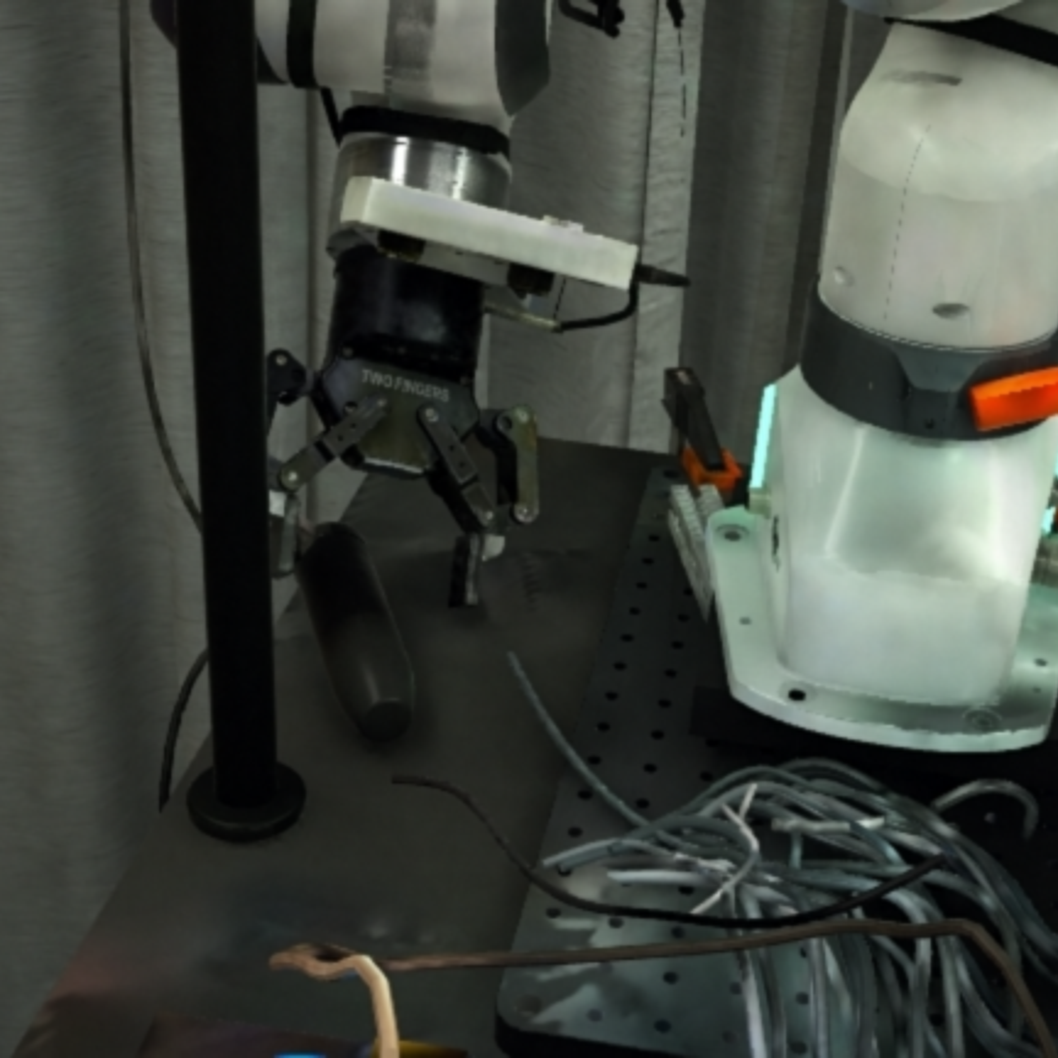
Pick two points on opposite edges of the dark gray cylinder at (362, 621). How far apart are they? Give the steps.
True size ≈ 3.8 cm
Endpoints: (315, 637), (391, 612)
Apparent size = √((391 - 315)² + (637 - 612)²) = 80 px
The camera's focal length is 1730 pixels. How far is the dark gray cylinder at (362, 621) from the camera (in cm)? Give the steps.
Depth = focal length × true size / apparent size = 1730 × 3.8 / 80 = 82.2 cm
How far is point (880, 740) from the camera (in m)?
0.733
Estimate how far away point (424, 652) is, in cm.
87.2
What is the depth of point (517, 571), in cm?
94.5
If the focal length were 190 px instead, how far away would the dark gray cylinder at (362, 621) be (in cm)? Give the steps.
Depth = focal length × true size / apparent size = 190 × 3.8 / 80 = 9.0 cm
